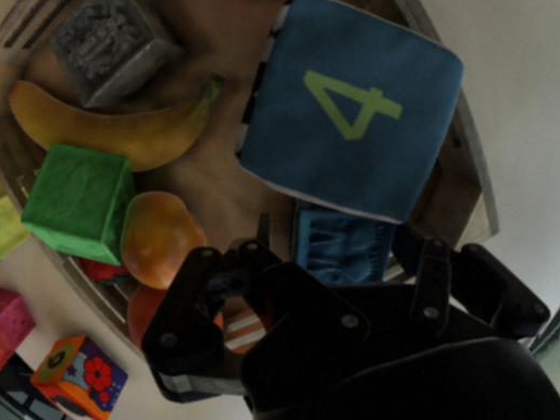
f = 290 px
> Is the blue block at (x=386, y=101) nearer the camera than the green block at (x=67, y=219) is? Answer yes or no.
Yes
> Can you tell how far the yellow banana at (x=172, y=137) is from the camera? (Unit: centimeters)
About 14.8 centimeters
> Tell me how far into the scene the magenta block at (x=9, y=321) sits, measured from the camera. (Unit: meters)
About 0.215 meters
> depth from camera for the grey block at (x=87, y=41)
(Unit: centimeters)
About 10.5 centimeters
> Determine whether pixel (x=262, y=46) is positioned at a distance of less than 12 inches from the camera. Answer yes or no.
Yes
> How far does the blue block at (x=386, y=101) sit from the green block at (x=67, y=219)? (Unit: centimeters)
About 15.9 centimeters
